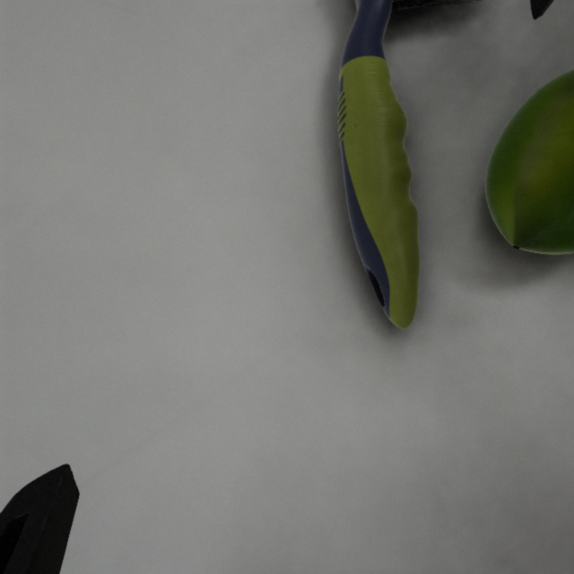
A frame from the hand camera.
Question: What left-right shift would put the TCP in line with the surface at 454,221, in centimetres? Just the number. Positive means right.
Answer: 6.6

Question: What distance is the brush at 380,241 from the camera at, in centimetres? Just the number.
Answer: 23.9

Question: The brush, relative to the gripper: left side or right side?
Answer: right

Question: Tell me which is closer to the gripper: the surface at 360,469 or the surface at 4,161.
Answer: surface at 360,469

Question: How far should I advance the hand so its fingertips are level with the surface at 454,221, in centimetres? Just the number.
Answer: 17.1

